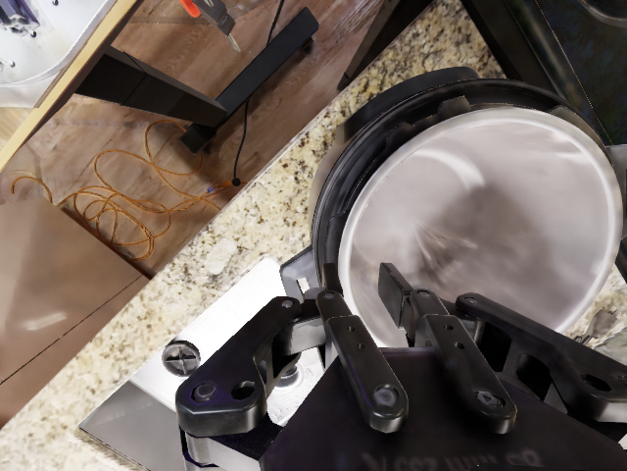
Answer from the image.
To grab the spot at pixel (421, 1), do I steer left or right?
Right.
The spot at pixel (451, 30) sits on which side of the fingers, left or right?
Right.
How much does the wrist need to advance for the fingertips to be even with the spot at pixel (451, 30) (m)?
0.234 m.
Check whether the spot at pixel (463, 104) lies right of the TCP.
Yep.
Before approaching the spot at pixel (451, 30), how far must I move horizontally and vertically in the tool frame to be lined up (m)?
Right: 0.151 m; up: 0.213 m.
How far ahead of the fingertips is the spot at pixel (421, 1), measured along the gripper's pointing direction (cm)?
30.1 cm.
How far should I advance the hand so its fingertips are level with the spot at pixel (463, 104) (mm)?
35 mm.
